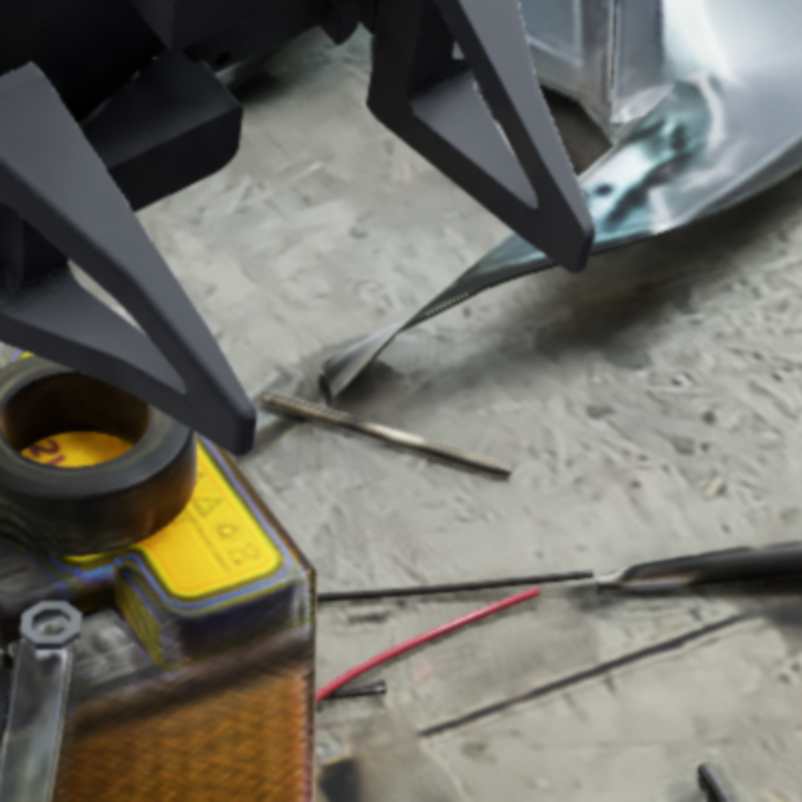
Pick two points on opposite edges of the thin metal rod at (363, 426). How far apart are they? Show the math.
Actual span: about 8.4 cm
Edges: (261, 395), (512, 472)
Span in pixels = sqrt((512 - 261)^2 + (472 - 395)^2) = 263 px
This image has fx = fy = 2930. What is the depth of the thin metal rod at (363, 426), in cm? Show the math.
Depth = focal length * actual span / span in pixels = 2930 * 8.4 / 263 = 93.6 cm
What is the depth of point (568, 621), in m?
0.845
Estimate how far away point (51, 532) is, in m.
0.656
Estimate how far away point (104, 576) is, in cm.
66.2
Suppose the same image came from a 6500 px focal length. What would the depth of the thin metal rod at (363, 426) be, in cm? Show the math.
Depth = focal length * actual span / span in pixels = 6500 * 8.4 / 263 = 207.6 cm
